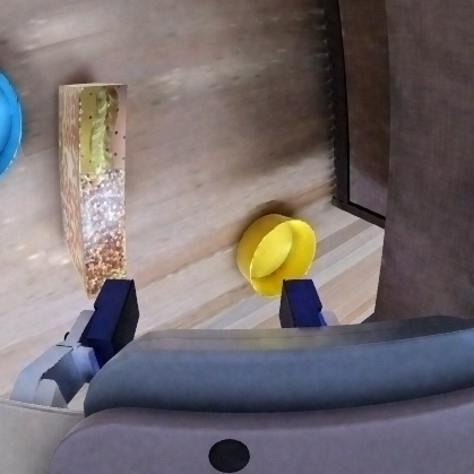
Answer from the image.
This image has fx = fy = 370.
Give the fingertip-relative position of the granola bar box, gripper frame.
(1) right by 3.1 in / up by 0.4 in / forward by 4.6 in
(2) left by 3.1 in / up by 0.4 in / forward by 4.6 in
2
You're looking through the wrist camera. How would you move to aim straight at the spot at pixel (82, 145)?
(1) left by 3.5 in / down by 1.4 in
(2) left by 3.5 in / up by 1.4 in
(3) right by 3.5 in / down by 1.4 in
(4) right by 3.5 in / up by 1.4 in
2
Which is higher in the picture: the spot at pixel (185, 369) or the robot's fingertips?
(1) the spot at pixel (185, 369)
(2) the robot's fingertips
2
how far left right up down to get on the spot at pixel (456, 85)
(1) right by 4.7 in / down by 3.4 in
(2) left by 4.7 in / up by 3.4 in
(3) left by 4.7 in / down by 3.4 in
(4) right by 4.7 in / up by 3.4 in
4
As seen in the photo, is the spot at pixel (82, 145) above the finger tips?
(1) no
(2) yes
2
